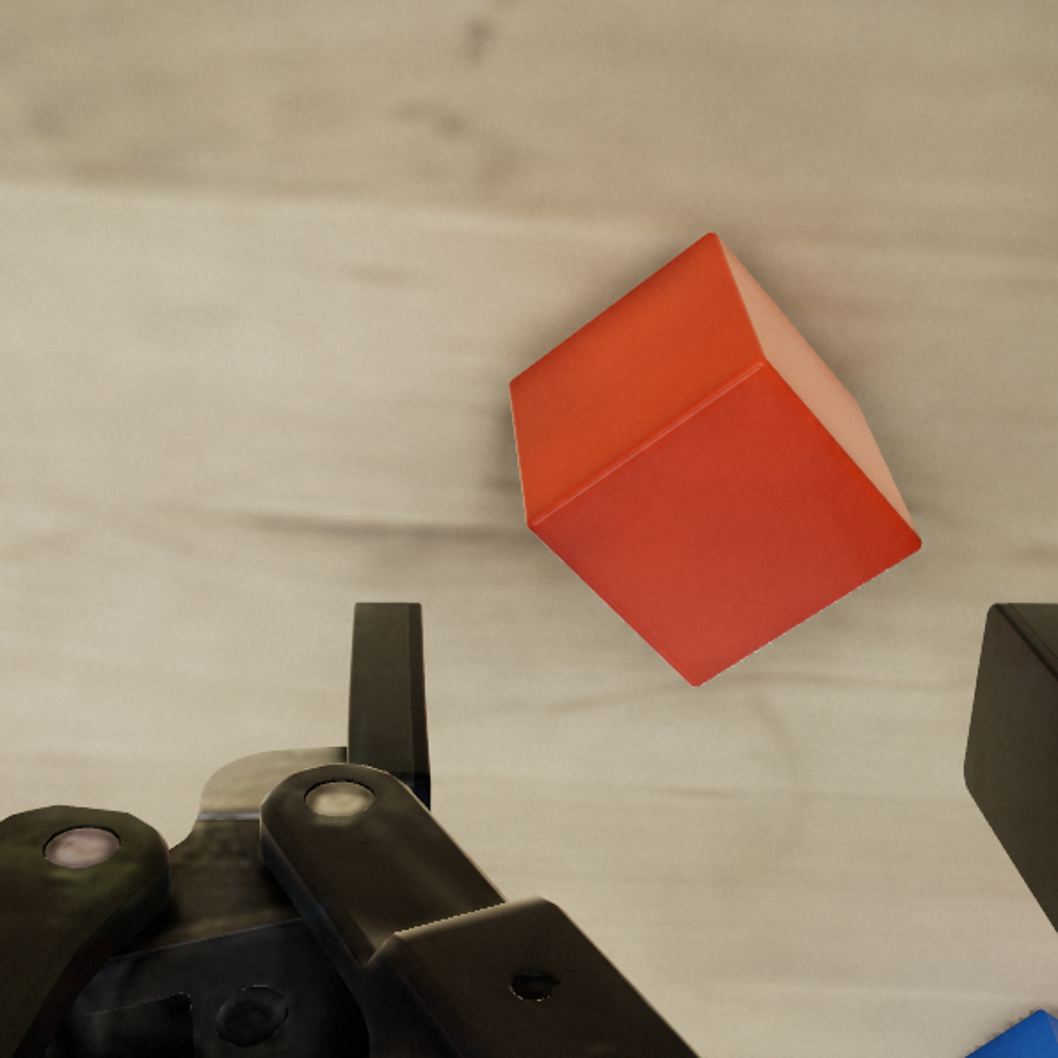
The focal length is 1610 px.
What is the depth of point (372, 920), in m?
0.10
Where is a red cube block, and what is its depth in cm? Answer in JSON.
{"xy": [653, 477], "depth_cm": 16.0}
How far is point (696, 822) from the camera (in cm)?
23.1
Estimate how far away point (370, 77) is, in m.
0.17
